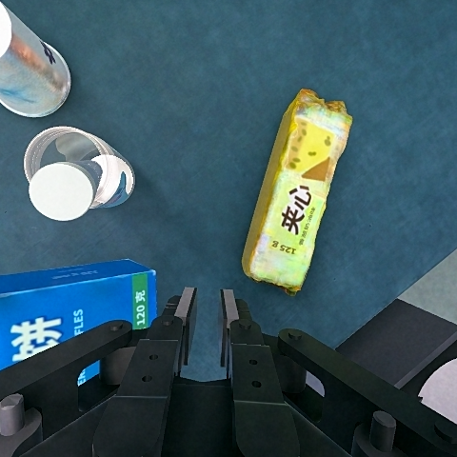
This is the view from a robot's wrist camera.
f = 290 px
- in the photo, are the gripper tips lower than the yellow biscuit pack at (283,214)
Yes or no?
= yes
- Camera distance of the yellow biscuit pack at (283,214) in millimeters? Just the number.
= 276
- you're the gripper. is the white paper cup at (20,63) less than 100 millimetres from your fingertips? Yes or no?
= no
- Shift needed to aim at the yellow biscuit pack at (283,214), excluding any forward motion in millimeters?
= 69 right, 36 up
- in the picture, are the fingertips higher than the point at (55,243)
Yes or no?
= no
